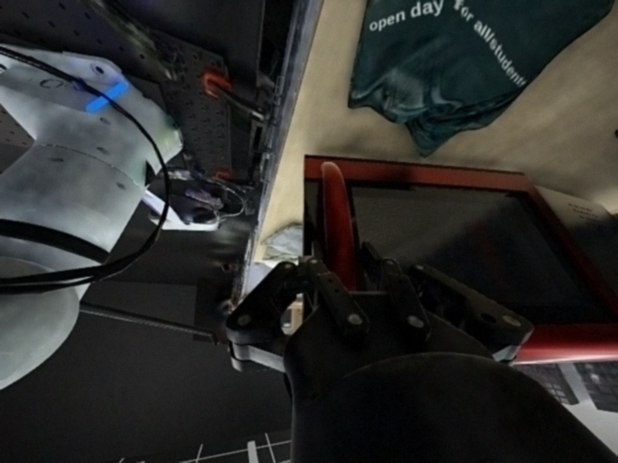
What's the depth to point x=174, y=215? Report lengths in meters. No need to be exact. The depth of point x=174, y=215 is 0.45 meters.
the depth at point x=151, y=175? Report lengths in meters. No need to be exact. The camera is separated from point x=151, y=175 by 0.29 meters.
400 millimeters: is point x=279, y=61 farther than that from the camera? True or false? True.
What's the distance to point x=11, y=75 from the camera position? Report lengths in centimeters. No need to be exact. Point x=11, y=75 is at a depth of 24 centimeters.
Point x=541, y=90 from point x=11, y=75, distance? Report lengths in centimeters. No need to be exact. A straight line from point x=541, y=90 to point x=11, y=75 would be 69 centimeters long.
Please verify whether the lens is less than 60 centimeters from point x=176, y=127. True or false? True.
